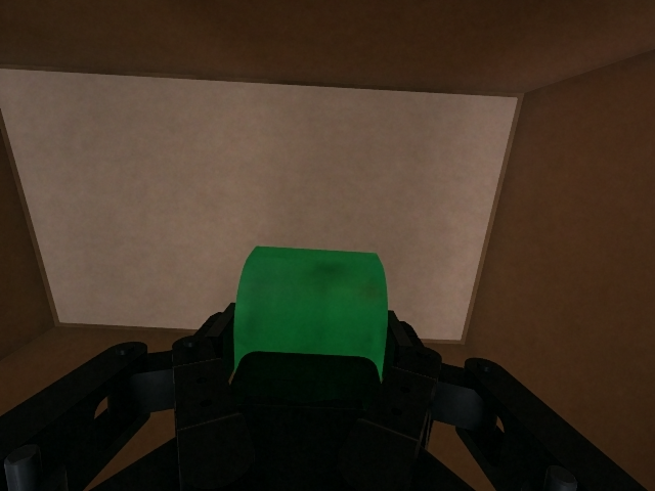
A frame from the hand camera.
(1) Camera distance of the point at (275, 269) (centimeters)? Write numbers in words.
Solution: Fourteen centimetres.
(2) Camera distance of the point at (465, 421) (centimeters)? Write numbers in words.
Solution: Ten centimetres.
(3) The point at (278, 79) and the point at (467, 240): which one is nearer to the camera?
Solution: The point at (278, 79).
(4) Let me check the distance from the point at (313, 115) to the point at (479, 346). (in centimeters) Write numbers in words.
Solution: Seventeen centimetres.
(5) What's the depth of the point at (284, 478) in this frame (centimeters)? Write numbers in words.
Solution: Six centimetres.
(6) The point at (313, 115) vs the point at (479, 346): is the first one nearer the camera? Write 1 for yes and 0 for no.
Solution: 1
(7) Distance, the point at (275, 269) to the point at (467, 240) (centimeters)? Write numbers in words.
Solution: Twelve centimetres.
